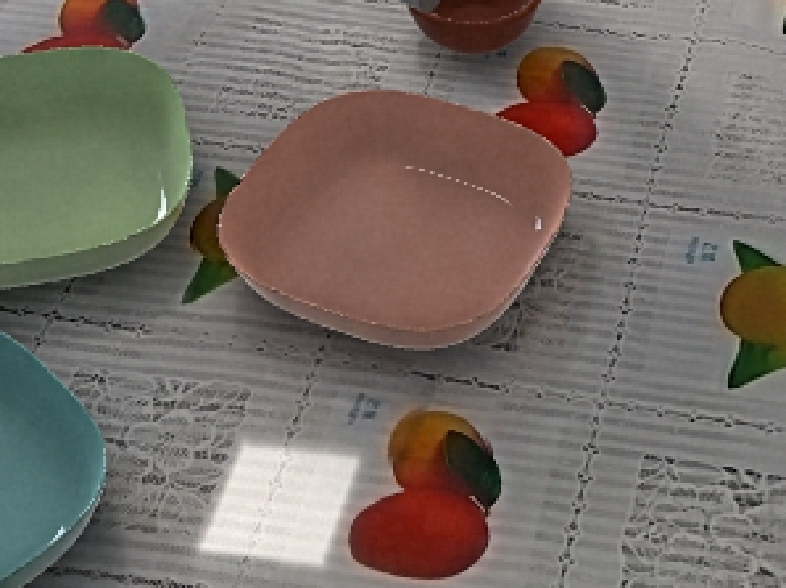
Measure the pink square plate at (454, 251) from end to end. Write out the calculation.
Real size ≈ 14.0 cm
Endpoints: (251, 168), (537, 263)
Apparent size = √((537 - 251)² + (263 - 168)²) = 301 px
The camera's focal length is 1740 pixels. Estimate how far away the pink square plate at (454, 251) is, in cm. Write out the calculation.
Distance = focal length · real size / apparent size = 1740 · 14.0 / 301 = 80.9 cm
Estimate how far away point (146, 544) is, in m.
0.694
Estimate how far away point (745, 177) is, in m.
0.854
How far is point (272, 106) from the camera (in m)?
0.877
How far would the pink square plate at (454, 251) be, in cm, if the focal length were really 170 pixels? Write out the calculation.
Distance = focal length · real size / apparent size = 170 · 14.0 / 301 = 7.9 cm
